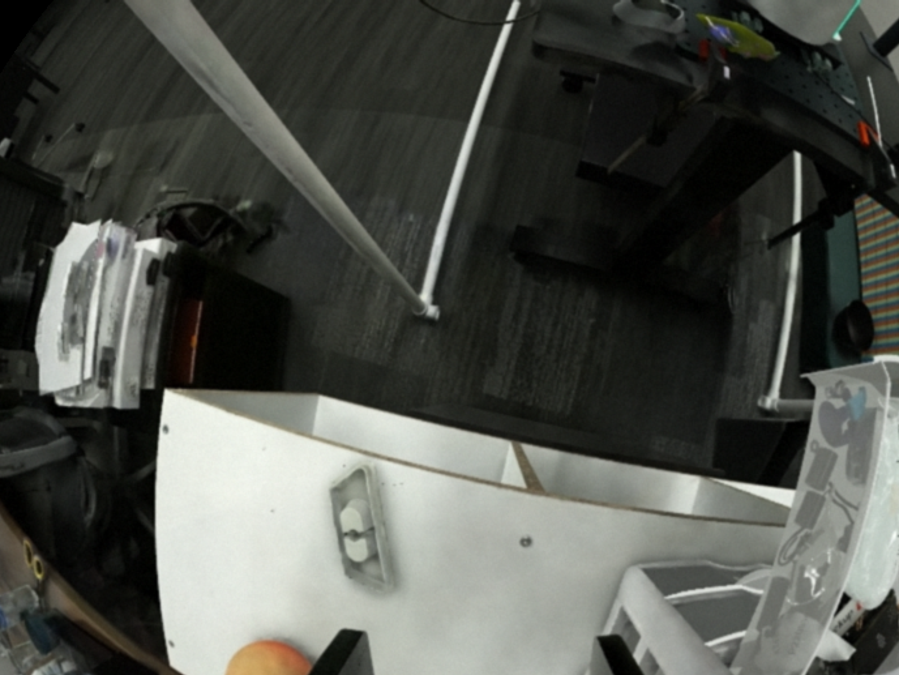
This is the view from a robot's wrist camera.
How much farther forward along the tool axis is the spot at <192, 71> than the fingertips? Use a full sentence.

The axial distance from the jaws to the spot at <192, 71> is 0.06 m.

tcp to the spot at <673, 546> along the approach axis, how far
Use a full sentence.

Along the tool axis, the spot at <673, 546> sits beyond the tool tip by 0.16 m.

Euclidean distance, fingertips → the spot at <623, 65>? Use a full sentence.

From the end effector fingertips to the spot at <623, 65> it is 0.44 m.

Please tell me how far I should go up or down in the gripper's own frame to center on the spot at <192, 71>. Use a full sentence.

Relative to where the jaws point in the wrist view, the spot at <192, 71> is 0.30 m up.

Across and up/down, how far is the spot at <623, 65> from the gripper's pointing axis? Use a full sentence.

The sideways and vertical offset from the gripper's axis to the spot at <623, 65> is 0.12 m right and 0.38 m up.

